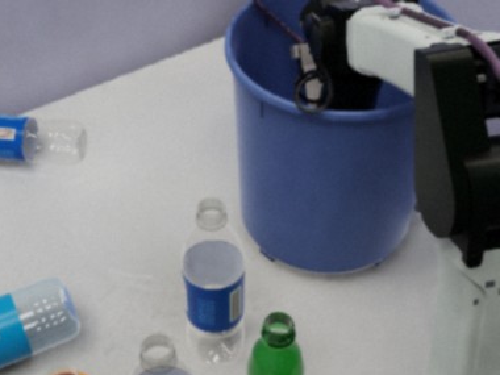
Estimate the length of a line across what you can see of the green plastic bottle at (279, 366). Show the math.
Real size ≈ 5.4 cm
Opposite edges: (246, 365), (305, 367)
Size in the image = √((305 − 246)² + (367 − 365)²) = 59 px
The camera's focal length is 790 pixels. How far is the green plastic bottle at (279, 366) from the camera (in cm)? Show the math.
Depth = focal length × real size ÷ size in the image = 790 × 5.4 ÷ 59 = 72.3 cm
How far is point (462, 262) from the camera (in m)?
0.535
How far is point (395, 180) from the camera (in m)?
0.826
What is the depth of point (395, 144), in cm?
77.9
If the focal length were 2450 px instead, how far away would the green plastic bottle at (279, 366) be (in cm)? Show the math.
Depth = focal length × real size ÷ size in the image = 2450 × 5.4 ÷ 59 = 224.2 cm
